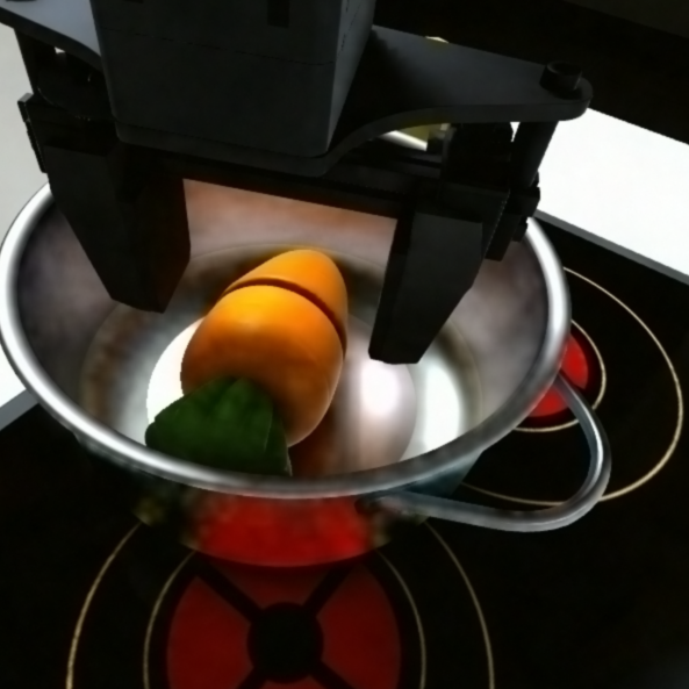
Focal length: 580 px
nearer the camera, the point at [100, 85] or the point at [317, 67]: point at [317, 67]
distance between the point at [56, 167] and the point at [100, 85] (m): 0.017
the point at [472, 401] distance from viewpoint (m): 0.164
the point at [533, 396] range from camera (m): 0.106
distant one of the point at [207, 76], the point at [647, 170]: point at [647, 170]
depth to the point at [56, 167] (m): 0.106
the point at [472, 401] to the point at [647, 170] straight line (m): 0.187
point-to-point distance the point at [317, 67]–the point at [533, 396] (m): 0.068
